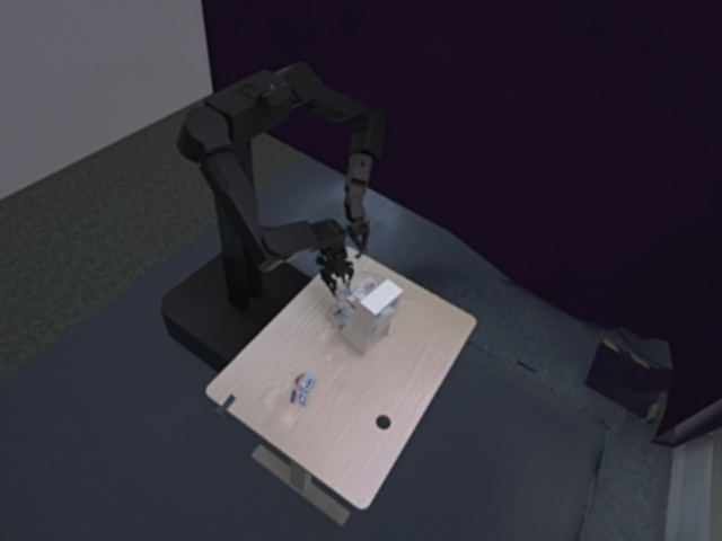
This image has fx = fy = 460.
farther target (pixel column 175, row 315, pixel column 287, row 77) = pixel column 175, row 315
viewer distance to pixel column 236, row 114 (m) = 1.28
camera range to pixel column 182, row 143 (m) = 1.25
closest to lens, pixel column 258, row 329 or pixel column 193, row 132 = pixel column 193, row 132
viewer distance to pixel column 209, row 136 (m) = 1.23
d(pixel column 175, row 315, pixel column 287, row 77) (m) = 1.23
